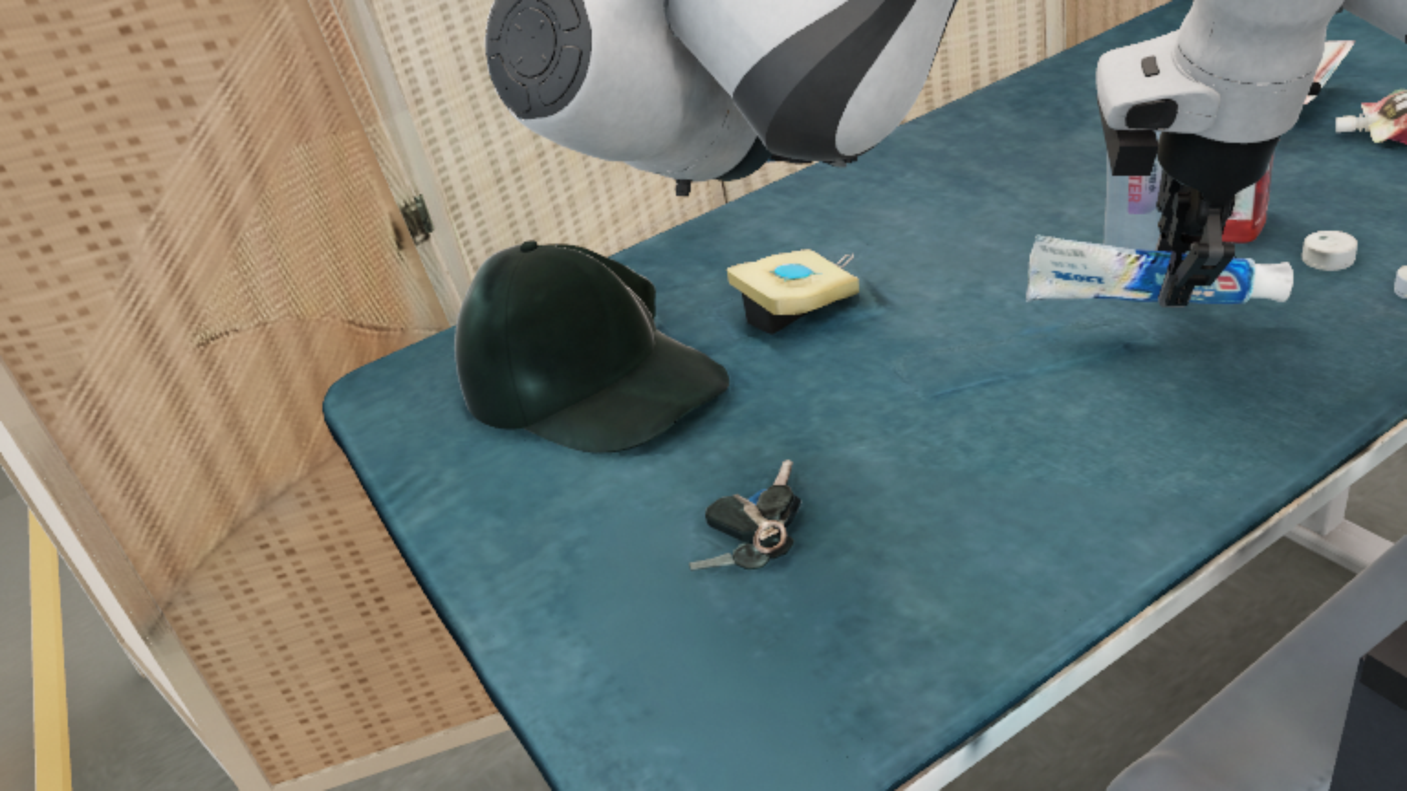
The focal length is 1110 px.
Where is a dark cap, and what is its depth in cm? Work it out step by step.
Location: (605, 367)
Edges: (458, 315), (727, 389)
Span in pixels = √((727 − 458)² + (389 − 315)²) = 279 px
True span ≈ 24.0 cm
Depth = focal length × true span / span in pixels = 1110 × 24.0 / 279 = 95.5 cm
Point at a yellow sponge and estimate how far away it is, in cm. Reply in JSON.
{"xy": [797, 277], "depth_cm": 101.5}
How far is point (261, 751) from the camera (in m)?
1.495
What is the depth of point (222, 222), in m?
1.095
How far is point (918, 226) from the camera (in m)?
1.146
